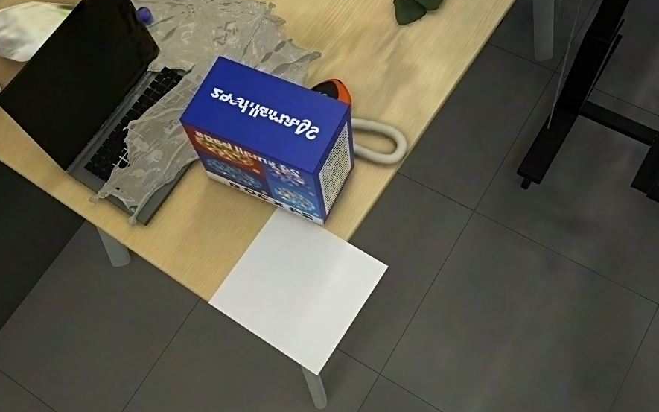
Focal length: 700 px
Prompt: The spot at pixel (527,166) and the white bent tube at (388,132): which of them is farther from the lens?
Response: the spot at pixel (527,166)

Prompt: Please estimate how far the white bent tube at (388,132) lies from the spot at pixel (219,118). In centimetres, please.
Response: 32.1 cm

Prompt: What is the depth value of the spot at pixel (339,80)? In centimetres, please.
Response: 124.8 cm

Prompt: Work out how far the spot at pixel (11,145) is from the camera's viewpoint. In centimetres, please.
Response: 128.6 cm

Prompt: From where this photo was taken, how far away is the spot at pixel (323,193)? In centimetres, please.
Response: 109.0 cm

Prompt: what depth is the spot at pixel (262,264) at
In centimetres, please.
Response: 115.7 cm

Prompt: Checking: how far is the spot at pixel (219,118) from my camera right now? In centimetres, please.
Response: 104.1 cm

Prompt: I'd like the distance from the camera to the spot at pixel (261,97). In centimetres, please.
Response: 105.0 cm

